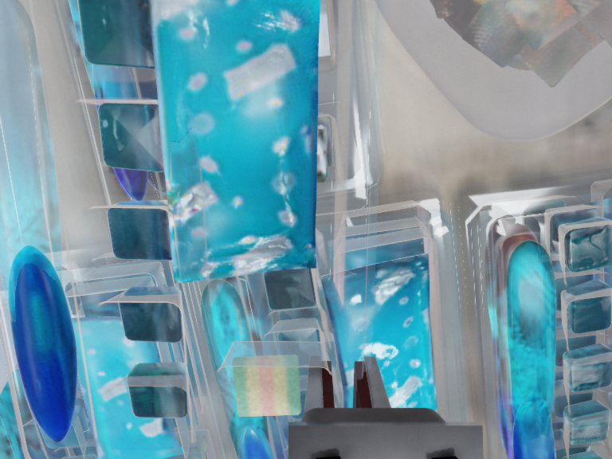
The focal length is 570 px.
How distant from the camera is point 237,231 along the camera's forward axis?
0.155m

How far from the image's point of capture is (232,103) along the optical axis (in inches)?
5.50

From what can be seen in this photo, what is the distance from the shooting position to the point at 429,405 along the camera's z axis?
24.3 cm

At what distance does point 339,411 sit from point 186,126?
3.17 inches

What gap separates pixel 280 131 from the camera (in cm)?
14.5

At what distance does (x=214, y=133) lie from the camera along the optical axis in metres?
0.143

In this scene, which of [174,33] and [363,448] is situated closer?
[363,448]

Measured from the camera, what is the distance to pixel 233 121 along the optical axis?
14.2 centimetres

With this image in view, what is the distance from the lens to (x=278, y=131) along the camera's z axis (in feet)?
0.474

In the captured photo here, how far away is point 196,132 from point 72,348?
0.243 ft

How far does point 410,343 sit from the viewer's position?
0.231m

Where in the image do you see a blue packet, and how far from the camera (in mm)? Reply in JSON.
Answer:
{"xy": [249, 156], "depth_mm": 146}

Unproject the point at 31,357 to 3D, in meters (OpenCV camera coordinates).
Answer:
(-0.078, 0.036, 0.163)

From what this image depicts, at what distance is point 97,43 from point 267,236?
0.213 feet

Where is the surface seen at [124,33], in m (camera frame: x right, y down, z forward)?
(-0.045, -0.049, 0.142)

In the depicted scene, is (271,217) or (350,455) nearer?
(350,455)

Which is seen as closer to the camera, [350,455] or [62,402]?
[350,455]

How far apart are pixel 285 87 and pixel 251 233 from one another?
0.133 ft
